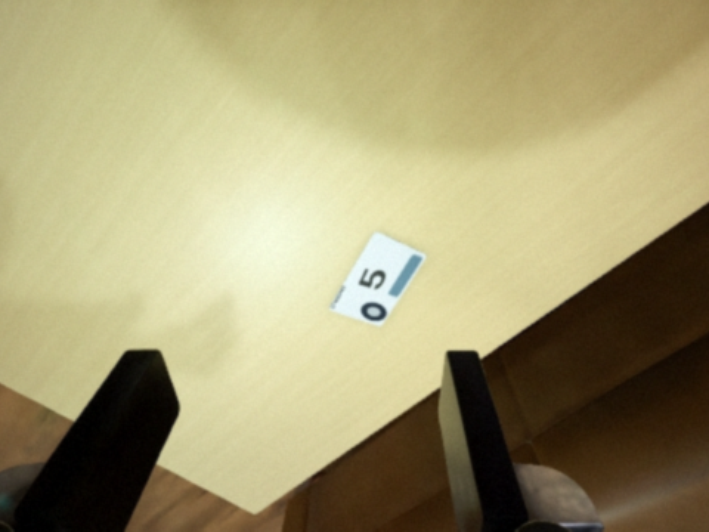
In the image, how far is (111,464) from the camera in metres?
0.077

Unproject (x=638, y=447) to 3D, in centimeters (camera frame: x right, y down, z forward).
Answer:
(35.8, 22.7, 51.2)

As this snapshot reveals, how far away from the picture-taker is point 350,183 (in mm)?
314

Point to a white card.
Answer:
(381, 290)

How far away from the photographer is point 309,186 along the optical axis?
12.45 inches

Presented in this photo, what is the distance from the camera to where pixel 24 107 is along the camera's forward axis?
29.6 cm

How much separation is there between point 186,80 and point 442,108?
0.573 ft

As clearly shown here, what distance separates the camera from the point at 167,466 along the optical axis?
18.95 inches

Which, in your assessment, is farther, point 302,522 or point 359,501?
point 302,522

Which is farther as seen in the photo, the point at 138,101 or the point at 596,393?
the point at 596,393

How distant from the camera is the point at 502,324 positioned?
0.372 meters

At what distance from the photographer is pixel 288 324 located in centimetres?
37.9

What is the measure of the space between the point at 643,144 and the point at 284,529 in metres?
1.075

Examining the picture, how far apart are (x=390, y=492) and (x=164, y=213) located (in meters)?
0.719

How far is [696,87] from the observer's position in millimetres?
273

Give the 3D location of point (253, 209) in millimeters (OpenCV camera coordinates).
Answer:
(-78, -44, 327)

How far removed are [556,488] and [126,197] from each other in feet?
1.128

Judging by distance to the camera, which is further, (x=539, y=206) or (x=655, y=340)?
(x=655, y=340)
